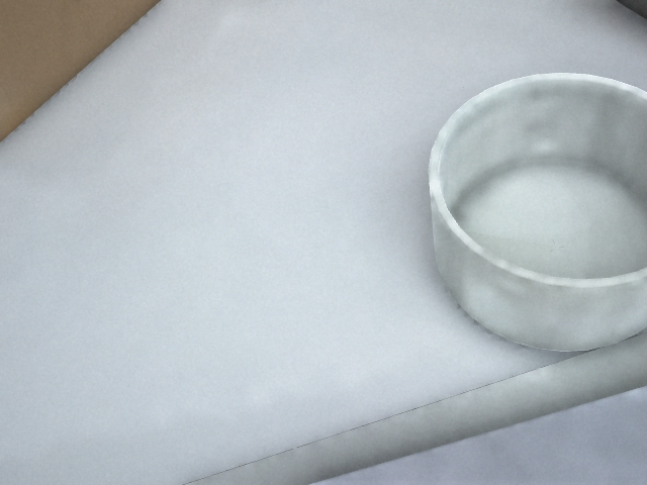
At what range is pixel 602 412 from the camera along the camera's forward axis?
0.842 ft

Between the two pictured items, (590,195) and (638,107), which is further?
(590,195)

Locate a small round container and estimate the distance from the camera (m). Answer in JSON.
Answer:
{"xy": [612, 237], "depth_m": 0.313}

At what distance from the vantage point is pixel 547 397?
0.28 meters

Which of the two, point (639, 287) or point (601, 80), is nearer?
point (639, 287)

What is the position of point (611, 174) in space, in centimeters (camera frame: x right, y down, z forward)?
(10.3, -2.4, 32.7)

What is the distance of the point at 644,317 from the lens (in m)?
0.28

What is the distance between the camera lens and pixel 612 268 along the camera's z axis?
0.31 metres

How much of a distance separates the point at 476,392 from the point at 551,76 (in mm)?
109

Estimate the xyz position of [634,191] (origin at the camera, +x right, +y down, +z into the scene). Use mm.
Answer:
(110, -18, 323)

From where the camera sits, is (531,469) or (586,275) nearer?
(531,469)

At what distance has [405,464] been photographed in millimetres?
253

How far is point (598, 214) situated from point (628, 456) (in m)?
0.10

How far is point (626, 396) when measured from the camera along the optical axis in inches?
10.19

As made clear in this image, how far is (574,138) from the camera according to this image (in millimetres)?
324

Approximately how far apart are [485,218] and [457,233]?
5.6 centimetres

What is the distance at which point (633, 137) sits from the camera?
0.31 m

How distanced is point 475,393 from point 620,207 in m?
0.09
